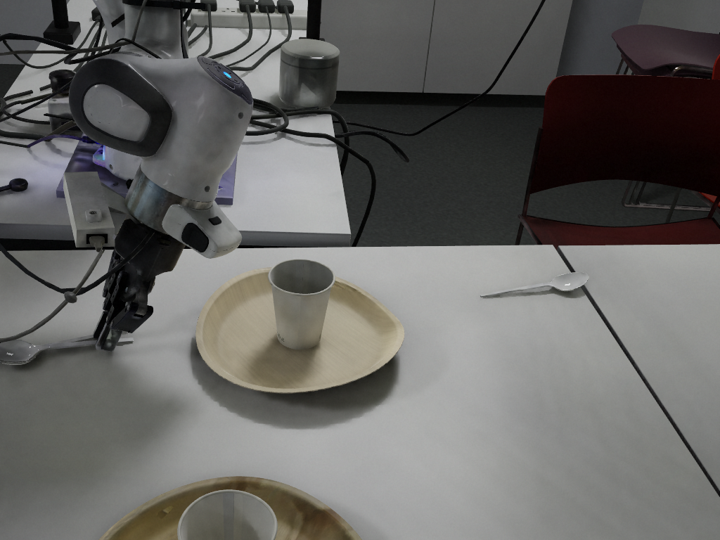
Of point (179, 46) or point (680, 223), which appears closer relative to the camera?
point (179, 46)

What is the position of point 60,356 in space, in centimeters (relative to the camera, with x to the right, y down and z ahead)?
(-34.8, 10.1, 96.0)

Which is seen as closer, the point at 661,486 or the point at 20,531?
the point at 20,531

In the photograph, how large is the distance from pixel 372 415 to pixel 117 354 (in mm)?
310

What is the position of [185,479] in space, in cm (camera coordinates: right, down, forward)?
(-17.3, 20.7, 82.1)

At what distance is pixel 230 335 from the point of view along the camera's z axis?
3.321ft

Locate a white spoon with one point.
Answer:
(16, 351)

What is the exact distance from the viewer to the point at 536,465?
0.877 m

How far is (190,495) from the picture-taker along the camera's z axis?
77.9cm

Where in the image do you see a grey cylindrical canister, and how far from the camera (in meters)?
(297, 65), 1.536 meters

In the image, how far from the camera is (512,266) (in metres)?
1.211

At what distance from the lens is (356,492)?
0.824 m

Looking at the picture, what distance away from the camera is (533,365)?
3.339 ft

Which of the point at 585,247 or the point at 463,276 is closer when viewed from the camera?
the point at 463,276

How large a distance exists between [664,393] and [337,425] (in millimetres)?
400

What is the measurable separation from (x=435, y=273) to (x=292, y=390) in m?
0.356

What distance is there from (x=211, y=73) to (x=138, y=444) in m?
0.387

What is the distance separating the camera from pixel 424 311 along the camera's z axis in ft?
3.594

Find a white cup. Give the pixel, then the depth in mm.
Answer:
(301,314), 962 mm

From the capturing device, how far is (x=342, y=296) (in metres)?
1.091
